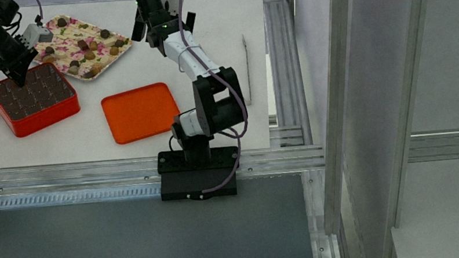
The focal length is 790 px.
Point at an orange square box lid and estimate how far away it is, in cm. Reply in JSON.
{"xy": [129, 122], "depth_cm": 210.4}
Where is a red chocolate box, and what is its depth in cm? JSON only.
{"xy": [61, 113], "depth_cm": 210.2}
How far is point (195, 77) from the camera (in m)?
1.65
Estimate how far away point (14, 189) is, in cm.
193.0
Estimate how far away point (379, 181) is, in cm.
184.2
